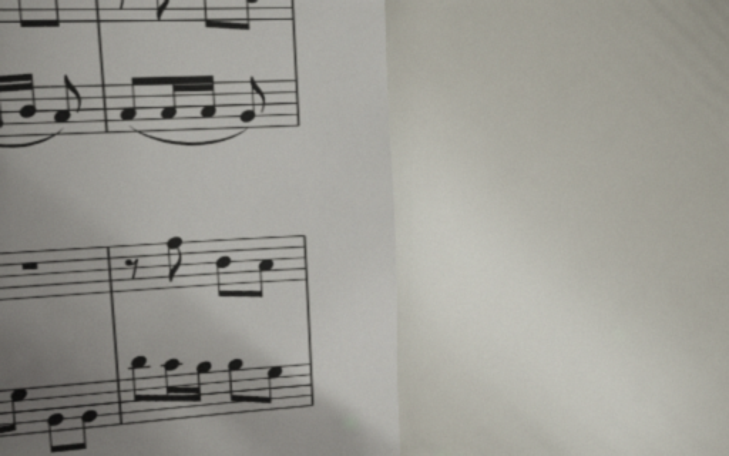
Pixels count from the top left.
A string stretched from the point at [567, 262] to the point at [399, 54] would measure 0.05 metres.
The estimated distance from the point at [4, 384] to the point at [315, 278] is 0.05 metres.
In this image, the depth of the point at [204, 268] is roughly 0.12 metres.
The range from the camera to the point at [567, 262] is 0.13 metres.
The distance from the camera to the point at [373, 87] is 0.12 metres.
The scene depth at the point at [315, 278] is 0.12 metres.
Measured from the camera, the point at [527, 188] is 0.13 metres away.
The range from the camera to the point at [399, 54] is 0.12 metres.
